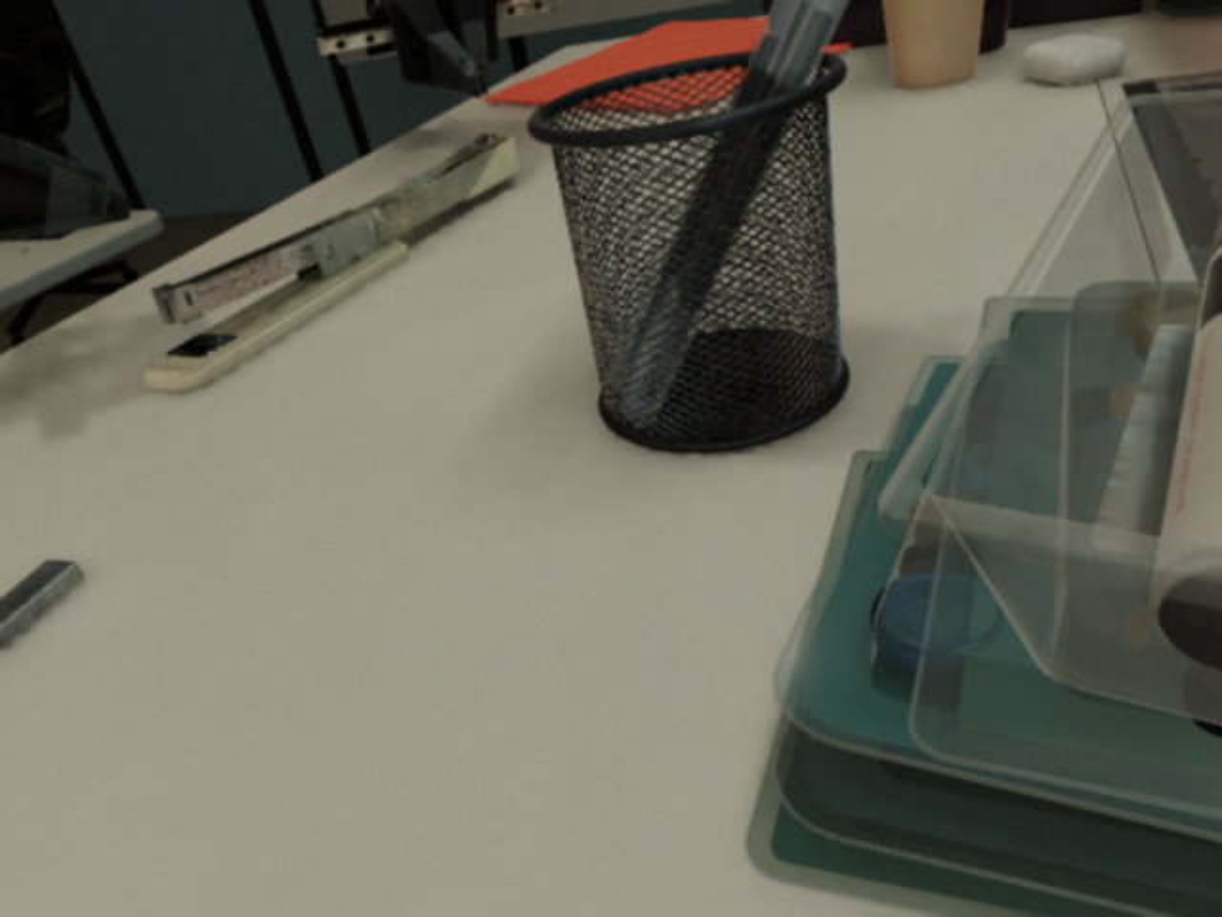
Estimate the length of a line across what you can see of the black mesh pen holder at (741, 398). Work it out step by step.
Real size ≈ 13.0 cm
Edges: (679, 61), (757, 446)
Apparent size = √((757 - 679)² + (446 - 61)²) = 393 px
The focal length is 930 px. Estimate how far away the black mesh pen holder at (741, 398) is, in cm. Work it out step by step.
Depth = focal length × real size / apparent size = 930 × 13.0 / 393 = 30.8 cm
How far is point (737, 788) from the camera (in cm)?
18.1
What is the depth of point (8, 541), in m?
0.323
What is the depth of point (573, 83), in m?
0.874
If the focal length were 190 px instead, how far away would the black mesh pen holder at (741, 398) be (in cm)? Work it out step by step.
Depth = focal length × real size / apparent size = 190 × 13.0 / 393 = 6.3 cm
